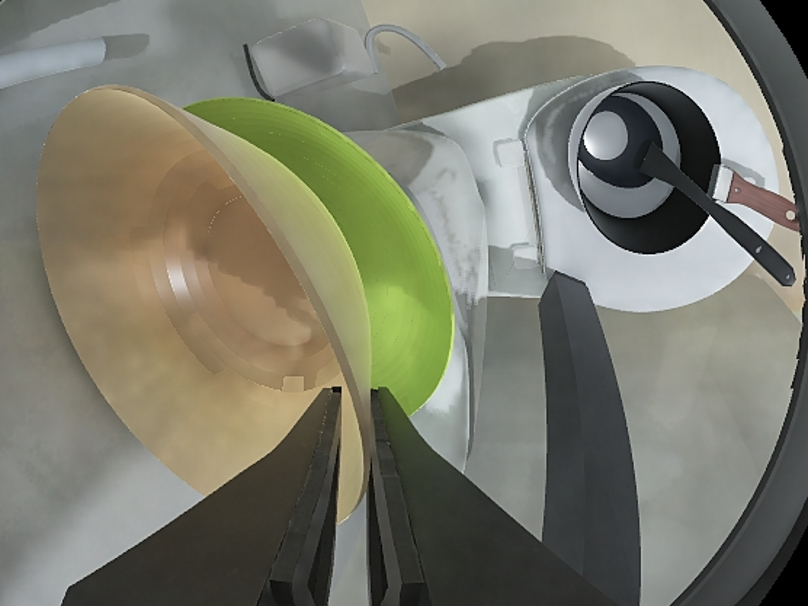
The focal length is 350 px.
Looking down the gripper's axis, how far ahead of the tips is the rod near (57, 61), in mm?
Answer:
77 millimeters
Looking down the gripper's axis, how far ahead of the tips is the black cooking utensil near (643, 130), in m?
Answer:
0.263 meters
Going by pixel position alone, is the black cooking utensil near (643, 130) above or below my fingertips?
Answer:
above
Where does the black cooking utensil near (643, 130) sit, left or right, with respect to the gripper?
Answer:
right
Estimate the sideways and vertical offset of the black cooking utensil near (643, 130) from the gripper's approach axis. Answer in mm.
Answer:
right: 321 millimeters, up: 119 millimeters
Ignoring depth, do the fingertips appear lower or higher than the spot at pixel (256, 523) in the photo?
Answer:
higher
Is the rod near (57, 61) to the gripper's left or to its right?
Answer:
left
